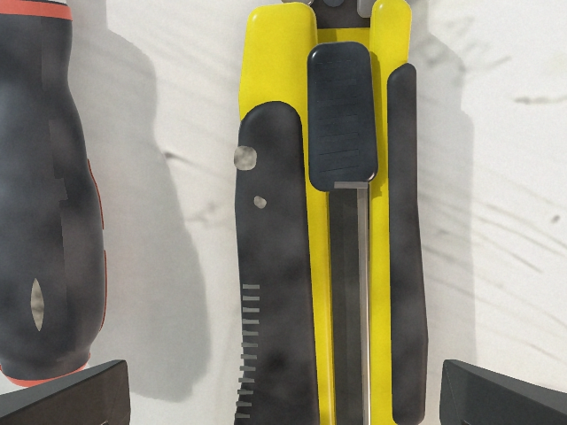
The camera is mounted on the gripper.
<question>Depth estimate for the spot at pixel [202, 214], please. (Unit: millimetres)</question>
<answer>Approximately 146 millimetres.</answer>
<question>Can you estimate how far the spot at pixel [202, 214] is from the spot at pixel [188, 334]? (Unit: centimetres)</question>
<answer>I get 3.4 centimetres.</answer>
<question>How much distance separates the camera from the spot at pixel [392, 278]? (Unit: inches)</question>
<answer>Close to 5.2 inches.</answer>
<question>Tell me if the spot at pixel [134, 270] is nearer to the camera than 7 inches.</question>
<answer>yes</answer>
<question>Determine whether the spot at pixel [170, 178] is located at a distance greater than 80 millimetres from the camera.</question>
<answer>yes</answer>
